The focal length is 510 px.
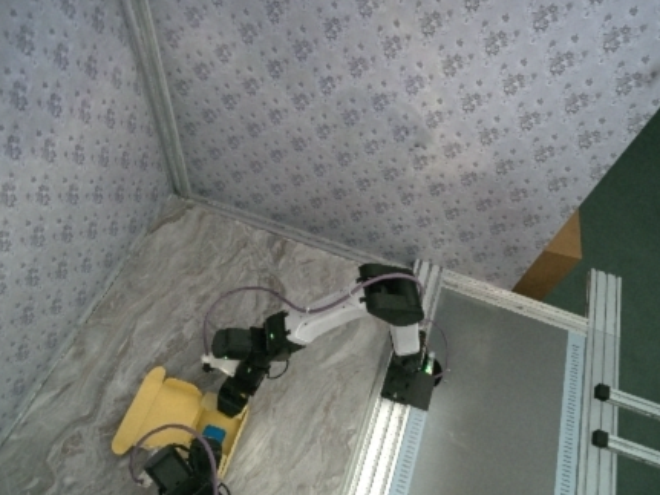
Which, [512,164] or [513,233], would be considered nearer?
[512,164]

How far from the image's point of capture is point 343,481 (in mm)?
1091

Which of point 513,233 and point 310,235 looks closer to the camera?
point 513,233

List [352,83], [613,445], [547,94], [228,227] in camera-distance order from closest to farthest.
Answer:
[547,94] < [352,83] < [613,445] < [228,227]

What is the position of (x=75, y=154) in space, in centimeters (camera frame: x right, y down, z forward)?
(-51.6, -19.0, 105.9)

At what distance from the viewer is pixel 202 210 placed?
145.6 centimetres

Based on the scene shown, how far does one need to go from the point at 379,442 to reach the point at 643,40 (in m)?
0.93

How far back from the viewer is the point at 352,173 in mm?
1249

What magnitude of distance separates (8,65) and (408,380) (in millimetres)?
1006

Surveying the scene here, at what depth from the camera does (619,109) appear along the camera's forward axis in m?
0.88

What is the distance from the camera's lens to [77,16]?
94.5 cm

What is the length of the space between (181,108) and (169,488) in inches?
34.10

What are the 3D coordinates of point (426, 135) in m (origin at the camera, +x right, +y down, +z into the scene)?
(0.206, -0.238, 1.077)

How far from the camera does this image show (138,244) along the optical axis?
1395 mm

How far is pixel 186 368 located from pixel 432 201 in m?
0.71

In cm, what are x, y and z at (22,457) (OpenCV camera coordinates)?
(-64.1, 43.8, 107.1)

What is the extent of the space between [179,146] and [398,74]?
0.66m

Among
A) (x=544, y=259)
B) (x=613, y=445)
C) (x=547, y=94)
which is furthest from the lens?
(x=544, y=259)

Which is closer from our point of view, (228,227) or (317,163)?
(317,163)

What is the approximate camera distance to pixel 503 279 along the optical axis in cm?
137.2

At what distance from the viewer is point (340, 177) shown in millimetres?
1273

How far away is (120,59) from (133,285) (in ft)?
1.77

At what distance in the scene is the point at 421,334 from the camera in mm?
1285
